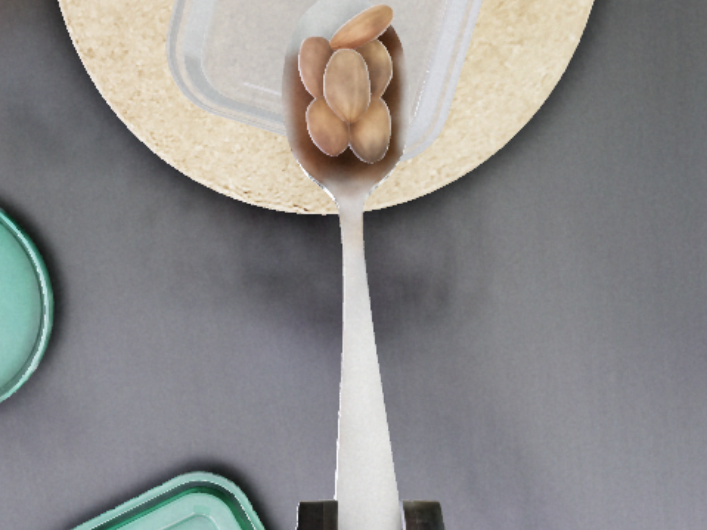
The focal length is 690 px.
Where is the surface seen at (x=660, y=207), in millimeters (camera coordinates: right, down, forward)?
(111, -21, 254)

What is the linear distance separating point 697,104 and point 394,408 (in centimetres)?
15.4

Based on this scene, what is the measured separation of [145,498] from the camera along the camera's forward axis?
25.9 cm

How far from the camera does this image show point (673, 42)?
9.62 inches

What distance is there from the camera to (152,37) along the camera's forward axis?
228mm

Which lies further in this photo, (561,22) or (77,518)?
(77,518)

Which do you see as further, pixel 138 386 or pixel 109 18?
pixel 138 386

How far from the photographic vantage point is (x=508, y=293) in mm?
257

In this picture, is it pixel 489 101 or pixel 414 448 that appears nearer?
pixel 489 101

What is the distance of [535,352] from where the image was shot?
261mm

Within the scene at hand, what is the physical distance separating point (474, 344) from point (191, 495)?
12.1 cm

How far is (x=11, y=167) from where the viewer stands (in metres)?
0.244

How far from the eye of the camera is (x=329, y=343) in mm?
258

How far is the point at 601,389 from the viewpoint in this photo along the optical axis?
0.264 m

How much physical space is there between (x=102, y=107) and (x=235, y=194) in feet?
0.189

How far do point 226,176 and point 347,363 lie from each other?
0.120 metres

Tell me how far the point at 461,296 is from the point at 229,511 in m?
0.120

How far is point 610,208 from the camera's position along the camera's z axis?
25.3 cm

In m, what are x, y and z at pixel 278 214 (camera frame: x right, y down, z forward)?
(-0.028, -0.018, 0.249)

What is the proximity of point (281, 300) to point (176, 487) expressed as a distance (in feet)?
0.277

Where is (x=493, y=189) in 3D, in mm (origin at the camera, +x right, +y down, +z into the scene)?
(51, -27, 251)
